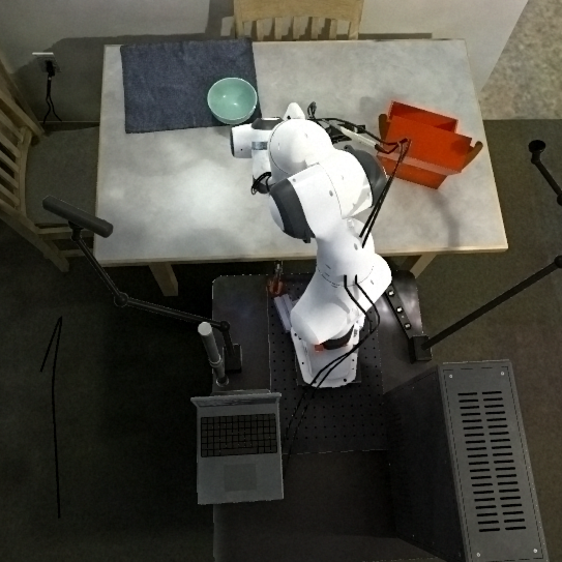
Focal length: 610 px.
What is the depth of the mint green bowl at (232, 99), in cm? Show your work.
True size ≈ 15.0 cm
Edges: (208, 100), (256, 100)
Apparent size = 256 - 208 = 48 px
Depth = focal length * true size / apparent size = 610 * 15.0 / 48 = 190.6 cm
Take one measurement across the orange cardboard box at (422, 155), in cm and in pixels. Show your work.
True size ≈ 21.9 cm
Edges: (415, 183), (435, 114)
Apparent size = sqrt((435 - 415)^2 + (183 - 114)^2) = 72 px
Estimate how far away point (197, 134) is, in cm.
190.6
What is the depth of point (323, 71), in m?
2.007
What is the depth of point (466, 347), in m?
2.462
